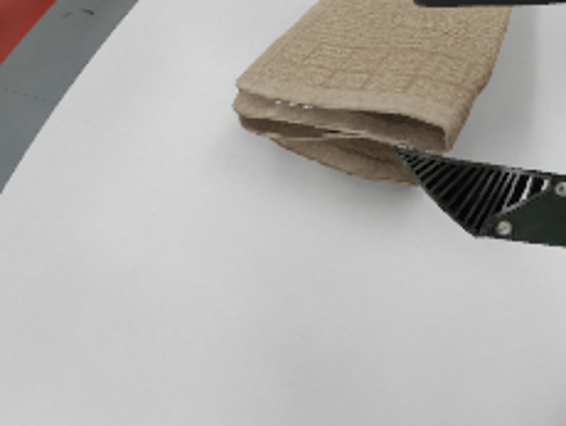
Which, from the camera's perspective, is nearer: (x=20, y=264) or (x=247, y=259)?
(x=247, y=259)

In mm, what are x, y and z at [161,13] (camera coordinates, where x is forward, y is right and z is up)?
(483, -137, 200)

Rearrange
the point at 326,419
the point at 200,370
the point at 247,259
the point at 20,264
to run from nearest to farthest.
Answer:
the point at 326,419 → the point at 200,370 → the point at 247,259 → the point at 20,264

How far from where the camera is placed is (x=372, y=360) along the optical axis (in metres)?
0.279

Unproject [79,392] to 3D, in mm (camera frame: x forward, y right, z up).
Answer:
(300, -139, -120)

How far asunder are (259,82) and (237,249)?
0.113 m

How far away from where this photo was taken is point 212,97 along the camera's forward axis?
1.333 feet

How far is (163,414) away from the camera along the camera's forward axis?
0.935 feet

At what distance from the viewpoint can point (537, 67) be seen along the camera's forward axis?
1.190 ft

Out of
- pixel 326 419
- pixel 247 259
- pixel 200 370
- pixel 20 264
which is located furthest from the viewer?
pixel 20 264

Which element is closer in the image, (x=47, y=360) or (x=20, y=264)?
(x=47, y=360)

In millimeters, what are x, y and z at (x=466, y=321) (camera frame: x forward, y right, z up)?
(278, 106, -68)

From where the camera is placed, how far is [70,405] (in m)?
0.296

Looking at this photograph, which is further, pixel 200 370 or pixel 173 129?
pixel 173 129

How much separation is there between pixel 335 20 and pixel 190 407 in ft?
0.980

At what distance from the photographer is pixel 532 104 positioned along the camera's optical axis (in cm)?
34.5

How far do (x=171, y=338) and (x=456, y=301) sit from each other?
0.589ft

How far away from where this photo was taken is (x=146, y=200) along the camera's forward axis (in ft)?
1.197

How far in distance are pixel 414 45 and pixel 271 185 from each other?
142 millimetres

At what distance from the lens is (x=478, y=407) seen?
0.825 feet

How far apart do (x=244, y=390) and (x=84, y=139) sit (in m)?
0.252

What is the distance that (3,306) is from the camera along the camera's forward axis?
1.118 ft

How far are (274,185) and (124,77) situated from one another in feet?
0.654
